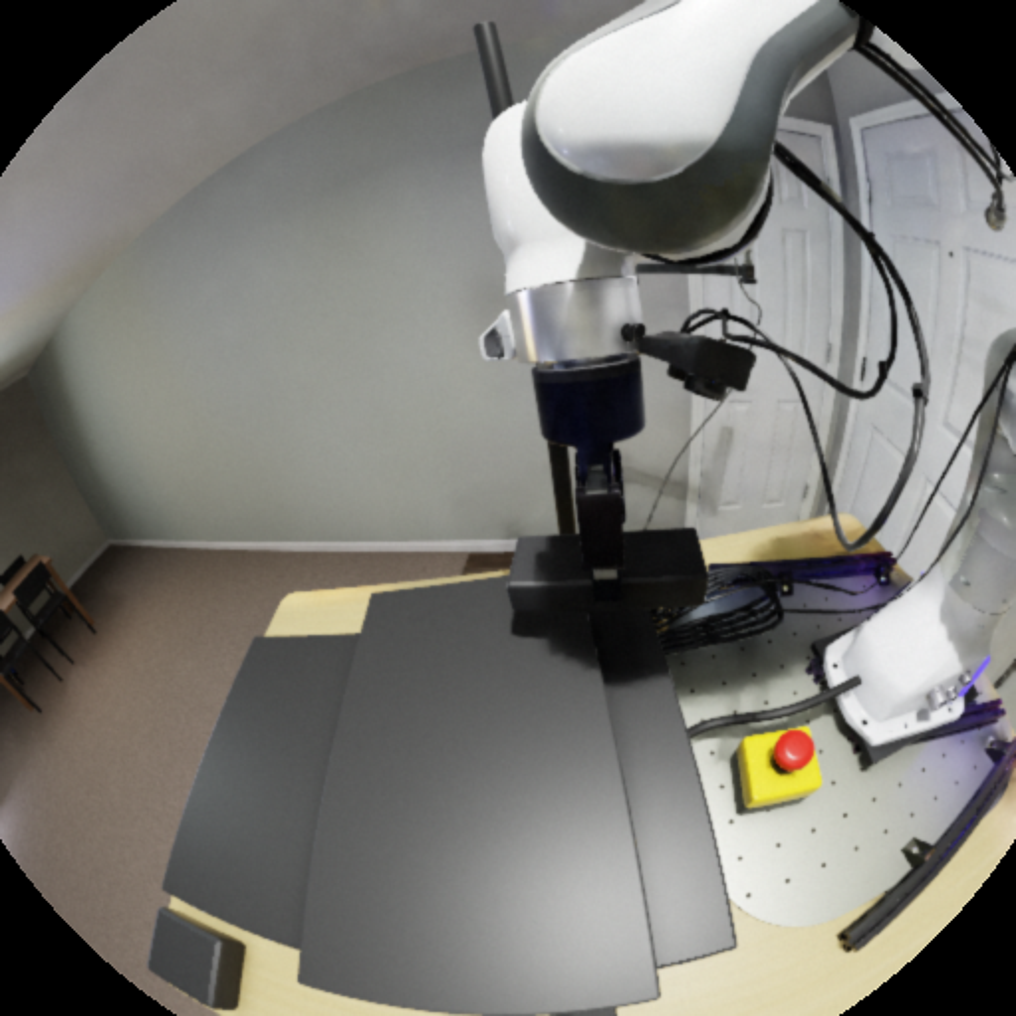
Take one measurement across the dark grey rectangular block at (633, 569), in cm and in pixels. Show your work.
Physical size ≈ 15.7 cm
Endpoints: (508, 576), (706, 566)
Size in pixels = √((706 - 508)² + (576 - 566)²) = 198 px
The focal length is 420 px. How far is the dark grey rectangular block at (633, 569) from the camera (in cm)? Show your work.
Distance from the camera = focal length · physical size / size in pixels = 420 · 15.7 / 198 = 33.3 cm
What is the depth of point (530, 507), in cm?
217.5
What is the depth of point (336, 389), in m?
1.953
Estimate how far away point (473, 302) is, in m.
1.605
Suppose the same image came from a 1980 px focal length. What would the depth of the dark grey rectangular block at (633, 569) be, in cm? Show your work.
Distance from the camera = focal length · physical size / size in pixels = 1980 · 15.7 / 198 = 157.0 cm
